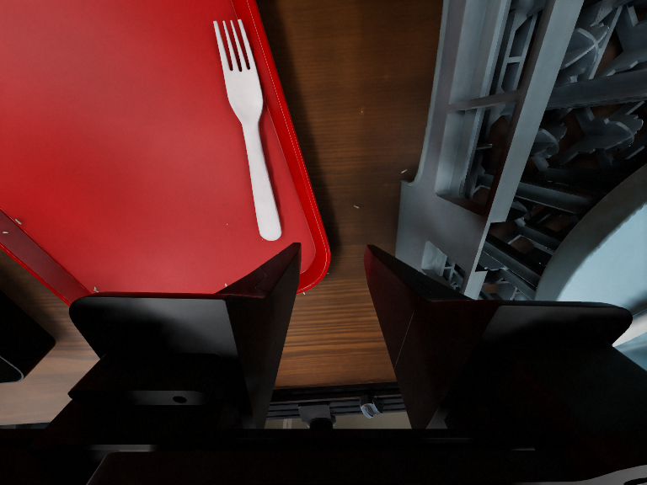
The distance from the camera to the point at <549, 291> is 0.112 m.
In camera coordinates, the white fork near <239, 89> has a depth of 0.152 m.
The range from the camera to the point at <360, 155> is 0.181 m.
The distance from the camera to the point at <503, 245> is 0.169 m.
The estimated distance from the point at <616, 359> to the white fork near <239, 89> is 0.211 m.
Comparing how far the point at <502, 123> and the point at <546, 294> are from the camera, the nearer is the point at <546, 294>.
